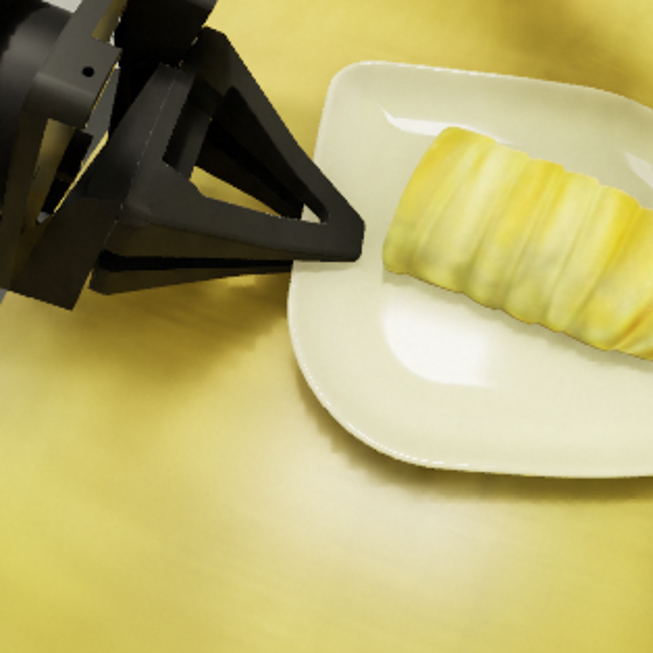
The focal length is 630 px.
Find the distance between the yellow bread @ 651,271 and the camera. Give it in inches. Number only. 6.2
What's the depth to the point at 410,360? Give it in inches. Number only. 7.2
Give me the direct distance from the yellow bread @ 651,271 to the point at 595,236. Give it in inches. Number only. 0.7
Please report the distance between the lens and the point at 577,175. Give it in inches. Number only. 6.9
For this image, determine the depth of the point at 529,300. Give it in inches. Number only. 6.8
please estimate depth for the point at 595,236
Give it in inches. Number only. 6.4
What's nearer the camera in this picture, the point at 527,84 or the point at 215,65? point at 215,65
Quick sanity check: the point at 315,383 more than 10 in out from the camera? no
